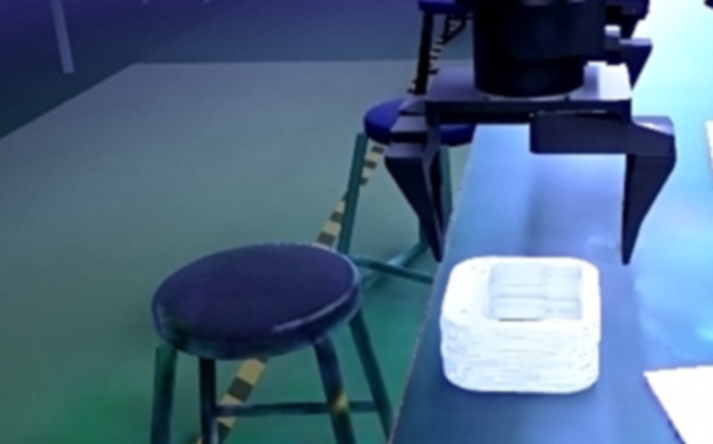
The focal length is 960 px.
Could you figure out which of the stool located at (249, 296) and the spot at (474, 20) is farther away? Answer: the stool located at (249, 296)
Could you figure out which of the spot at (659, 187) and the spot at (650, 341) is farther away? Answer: the spot at (650, 341)
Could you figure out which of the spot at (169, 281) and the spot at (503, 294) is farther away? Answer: the spot at (169, 281)
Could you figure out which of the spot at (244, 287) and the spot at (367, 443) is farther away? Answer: the spot at (367, 443)
